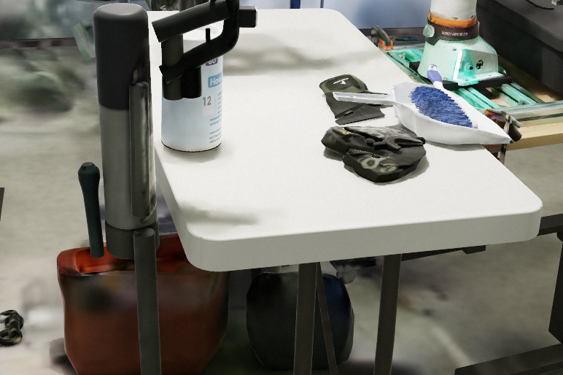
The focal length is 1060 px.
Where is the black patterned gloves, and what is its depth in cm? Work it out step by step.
Pixel: (389, 146)
Edge pixels: (331, 150), (422, 158)
Apparent size = √((422 - 331)² + (158 - 150)²) = 91 px
Actual size ≈ 16.4 cm
Depth = focal length · actual size / apparent size = 1060 · 16.4 / 91 = 191.0 cm
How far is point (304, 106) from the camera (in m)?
2.13
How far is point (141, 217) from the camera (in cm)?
166.0
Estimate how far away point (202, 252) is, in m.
1.60
